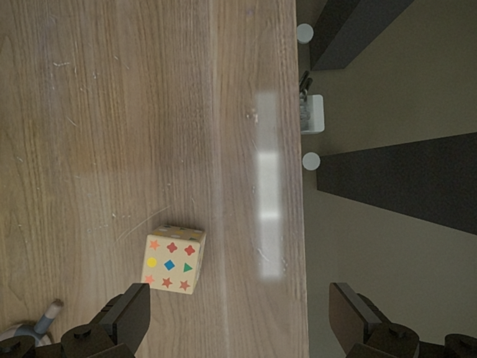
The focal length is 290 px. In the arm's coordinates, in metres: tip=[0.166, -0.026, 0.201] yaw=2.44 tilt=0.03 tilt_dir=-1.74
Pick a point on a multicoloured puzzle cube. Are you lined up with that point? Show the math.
Multicoloured puzzle cube: pixel (182, 257)
Going straight down, the gripper lands at: (240, 219)
Offset right in the picture ≈ -0.062 m
Offset up in the picture ≈ -0.031 m
Picture right, in the arm's axes = (cos(yaw), sin(yaw)) = (cos(2.44), sin(2.44)) = (-0.764, 0.645)
Picture up, in the arm's axes = (-sin(yaw), cos(yaw)) = (-0.645, -0.764)
Move = offset right × picture right + offset up × picture up = -0.062 × (-0.764, 0.645) + (-0.031) × (-0.645, -0.764) = (0.067, -0.016) m
Target = tip + move = (0.166, -0.026) + (0.067, -0.016) = (0.233, -0.042) m
Length of the move = √(0.067² + (-0.016)²) = 0.069 m
Lined up (within 0.02 m)? 0.069 ≥ 0.02, so no
